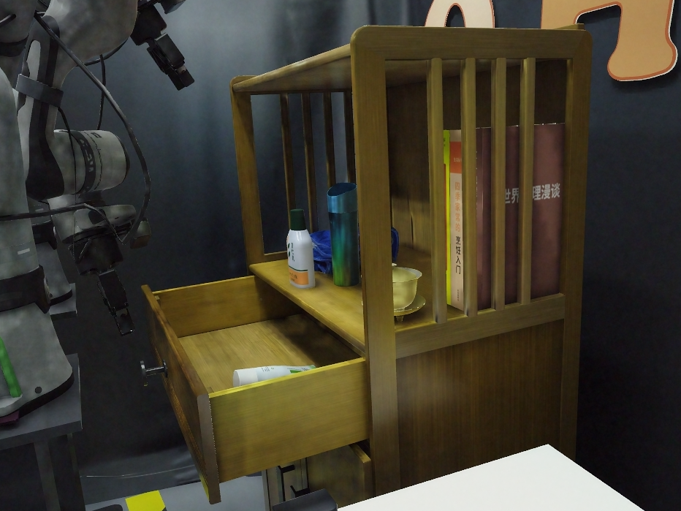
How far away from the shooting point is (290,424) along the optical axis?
0.801m

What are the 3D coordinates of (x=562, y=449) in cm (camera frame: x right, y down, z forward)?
(39.4, 34.4, 101.6)

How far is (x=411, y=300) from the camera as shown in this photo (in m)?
0.920

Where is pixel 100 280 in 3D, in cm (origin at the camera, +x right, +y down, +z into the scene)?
(-38.2, 4.0, 91.7)

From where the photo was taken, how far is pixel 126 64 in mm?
1754

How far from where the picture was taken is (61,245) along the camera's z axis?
1.786 meters

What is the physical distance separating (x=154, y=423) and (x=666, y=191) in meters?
1.668

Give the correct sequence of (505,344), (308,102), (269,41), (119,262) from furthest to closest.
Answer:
(269,41)
(308,102)
(119,262)
(505,344)

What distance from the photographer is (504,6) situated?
4.806ft

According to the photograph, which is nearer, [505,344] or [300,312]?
[505,344]

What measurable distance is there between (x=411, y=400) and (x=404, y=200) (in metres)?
0.683

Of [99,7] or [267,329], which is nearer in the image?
[99,7]

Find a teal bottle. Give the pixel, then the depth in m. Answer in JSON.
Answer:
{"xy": [345, 251], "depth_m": 1.115}

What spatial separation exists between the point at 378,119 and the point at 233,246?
126.4 cm

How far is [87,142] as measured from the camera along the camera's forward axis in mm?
883

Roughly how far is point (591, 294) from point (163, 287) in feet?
4.228

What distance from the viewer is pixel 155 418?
1.947 m

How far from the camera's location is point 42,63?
0.792m
